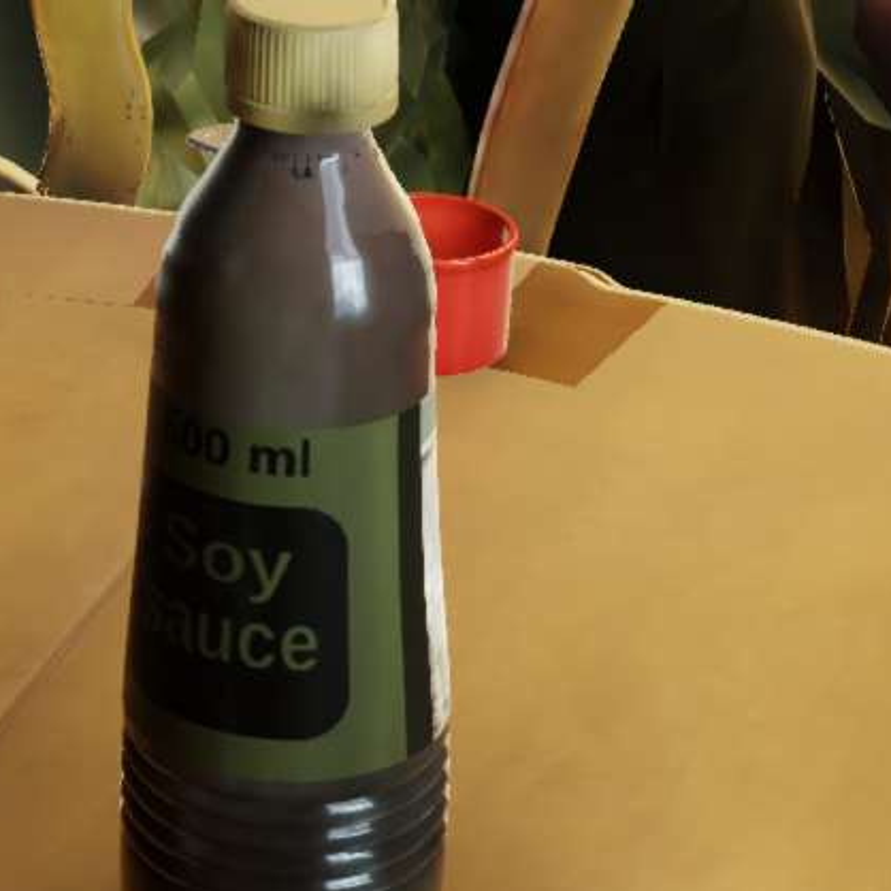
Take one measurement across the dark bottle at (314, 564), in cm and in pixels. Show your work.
Physical size ≈ 6.1 cm
Endpoints: (134, 560), (440, 567)
Size in pixels = sqrt((440 - 134)^2 + (567 - 560)^2) = 306 px
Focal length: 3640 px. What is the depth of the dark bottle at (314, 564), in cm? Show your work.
Depth = focal length * physical size / size in pixels = 3640 * 6.1 / 306 = 72.6 cm
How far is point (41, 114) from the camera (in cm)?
278.9
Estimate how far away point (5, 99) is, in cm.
277.0
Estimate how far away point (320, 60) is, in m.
0.668
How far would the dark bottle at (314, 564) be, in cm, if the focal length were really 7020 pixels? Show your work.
Depth = focal length * physical size / size in pixels = 7020 * 6.1 / 306 = 139.9 cm
